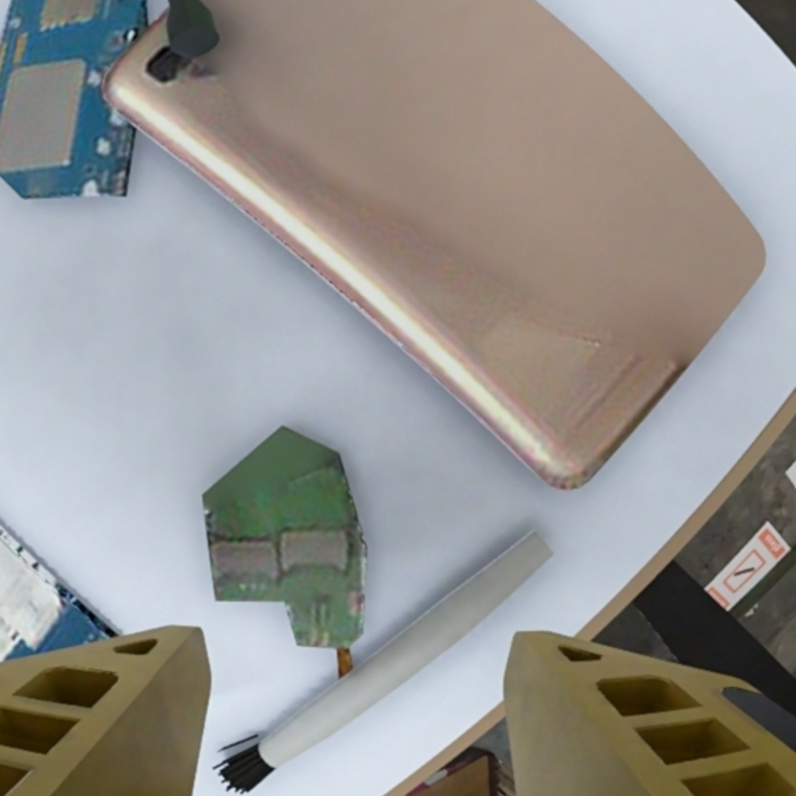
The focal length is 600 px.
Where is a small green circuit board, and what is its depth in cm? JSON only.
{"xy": [290, 517], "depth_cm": 14.2}
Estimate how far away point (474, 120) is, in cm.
11.6
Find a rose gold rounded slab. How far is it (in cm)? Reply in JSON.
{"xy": [434, 202], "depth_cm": 12.0}
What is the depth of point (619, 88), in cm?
11.4
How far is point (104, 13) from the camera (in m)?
0.114
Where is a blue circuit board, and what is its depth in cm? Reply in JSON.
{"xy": [19, 606], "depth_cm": 14.7}
